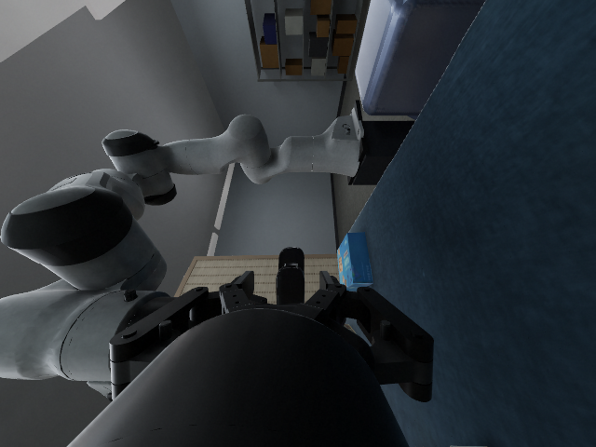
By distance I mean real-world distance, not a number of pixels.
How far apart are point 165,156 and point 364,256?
640mm

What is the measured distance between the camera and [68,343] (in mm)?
169

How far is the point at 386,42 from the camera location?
0.334 m

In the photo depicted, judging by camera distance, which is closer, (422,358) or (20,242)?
(422,358)

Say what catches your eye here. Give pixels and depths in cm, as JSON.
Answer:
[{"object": "blue cookie box", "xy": [346, 253], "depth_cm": 51.0}, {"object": "dark grey stapler", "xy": [295, 278], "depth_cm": 16.6}]

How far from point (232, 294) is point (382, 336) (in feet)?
0.271

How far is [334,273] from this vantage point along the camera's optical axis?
1.210m

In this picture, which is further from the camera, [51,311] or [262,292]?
[262,292]

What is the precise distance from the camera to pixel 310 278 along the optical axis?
118.5cm

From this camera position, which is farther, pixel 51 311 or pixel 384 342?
pixel 51 311

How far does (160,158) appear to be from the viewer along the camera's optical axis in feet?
1.737

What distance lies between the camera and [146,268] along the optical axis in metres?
0.265

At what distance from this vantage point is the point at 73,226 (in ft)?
0.615

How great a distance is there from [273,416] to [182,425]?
0.037 feet

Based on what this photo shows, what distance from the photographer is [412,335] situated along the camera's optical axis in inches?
3.07

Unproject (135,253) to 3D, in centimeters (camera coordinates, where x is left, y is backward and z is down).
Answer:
(22.2, -24.7, 4.1)

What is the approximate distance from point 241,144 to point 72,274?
0.414 metres

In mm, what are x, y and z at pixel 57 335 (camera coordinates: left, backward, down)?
(230, -173, 107)
